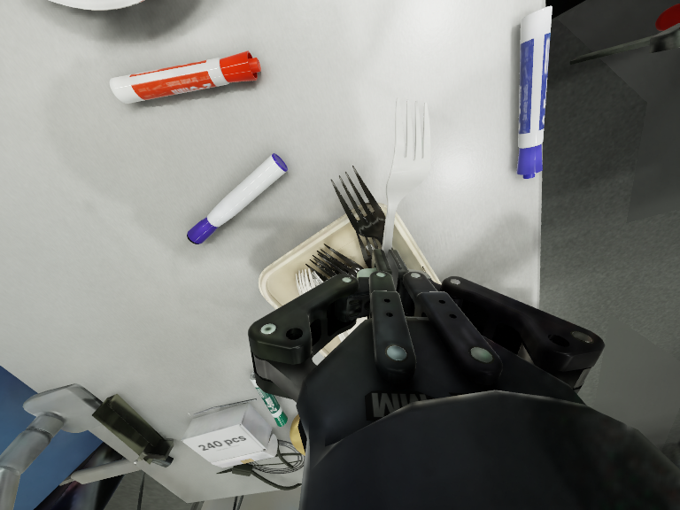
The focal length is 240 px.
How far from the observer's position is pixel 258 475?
48.6 cm

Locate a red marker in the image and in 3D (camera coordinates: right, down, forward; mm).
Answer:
(141, 91), at (-160, -132, 197)

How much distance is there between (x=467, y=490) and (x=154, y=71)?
0.943ft

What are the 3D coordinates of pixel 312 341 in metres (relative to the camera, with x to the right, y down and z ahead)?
(-0.012, 0.039, 0.110)

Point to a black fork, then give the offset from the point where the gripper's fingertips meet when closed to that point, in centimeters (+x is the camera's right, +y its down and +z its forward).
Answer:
(370,224), offset (-0.6, -3.1, 3.0)

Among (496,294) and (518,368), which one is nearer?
(518,368)

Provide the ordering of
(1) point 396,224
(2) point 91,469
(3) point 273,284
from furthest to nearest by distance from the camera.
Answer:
(2) point 91,469, (3) point 273,284, (1) point 396,224

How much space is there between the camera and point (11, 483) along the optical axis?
1.127 feet

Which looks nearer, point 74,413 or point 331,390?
point 331,390

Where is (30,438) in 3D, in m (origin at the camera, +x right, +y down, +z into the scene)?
(-0.465, 0.276, 0.367)

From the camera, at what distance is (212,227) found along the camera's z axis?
24.9 centimetres

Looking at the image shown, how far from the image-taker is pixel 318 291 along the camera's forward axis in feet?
0.37

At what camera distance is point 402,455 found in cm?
3.6

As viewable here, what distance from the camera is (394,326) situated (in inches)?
3.32

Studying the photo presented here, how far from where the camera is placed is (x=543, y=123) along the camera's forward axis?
20.2 cm

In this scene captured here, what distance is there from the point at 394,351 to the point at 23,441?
616 mm

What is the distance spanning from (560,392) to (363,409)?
5.7 centimetres

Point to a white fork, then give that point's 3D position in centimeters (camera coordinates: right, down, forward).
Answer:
[405, 166], at (3.6, -4.7, 13.2)

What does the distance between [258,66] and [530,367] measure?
253 millimetres

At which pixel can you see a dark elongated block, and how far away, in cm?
(121,421), 41.0 cm

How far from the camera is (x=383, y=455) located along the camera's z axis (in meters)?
0.04

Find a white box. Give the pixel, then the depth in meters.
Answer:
(217, 433), 0.381 meters
